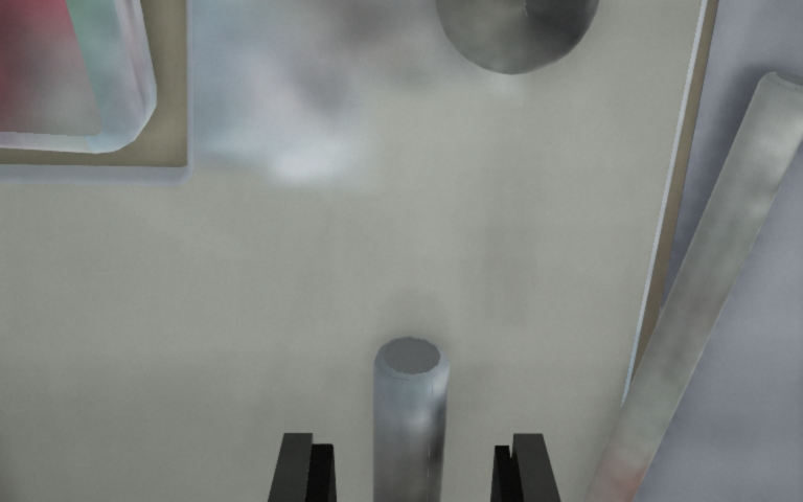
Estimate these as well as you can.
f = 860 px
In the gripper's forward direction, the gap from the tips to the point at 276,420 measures 2cm.
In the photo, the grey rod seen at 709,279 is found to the right of the gripper.
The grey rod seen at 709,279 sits 12cm from the camera.
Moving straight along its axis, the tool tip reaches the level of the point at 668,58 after 2cm.
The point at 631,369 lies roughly 4cm from the fingertips.
